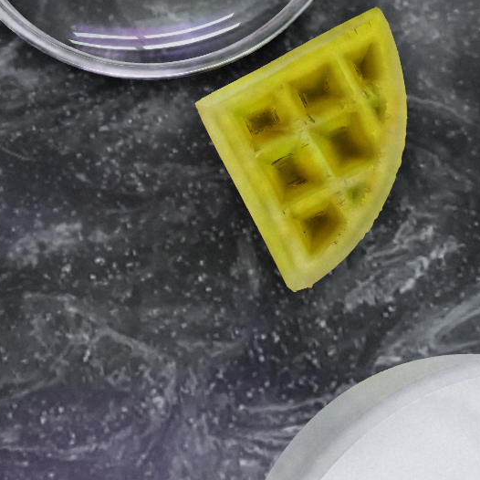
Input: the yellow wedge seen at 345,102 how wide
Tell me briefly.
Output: Probably around 70 mm.
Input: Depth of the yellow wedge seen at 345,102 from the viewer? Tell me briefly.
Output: 247 mm.
